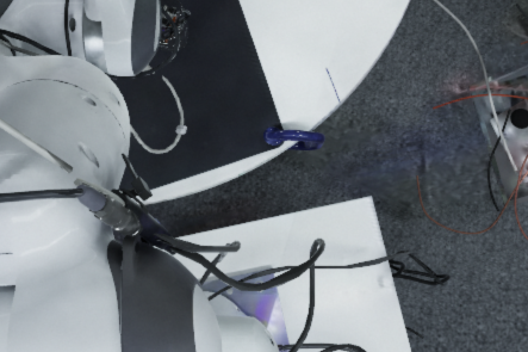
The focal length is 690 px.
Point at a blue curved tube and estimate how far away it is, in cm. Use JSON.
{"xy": [274, 137], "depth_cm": 111.8}
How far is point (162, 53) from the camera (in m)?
1.20
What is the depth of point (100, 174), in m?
0.44
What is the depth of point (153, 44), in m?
0.71
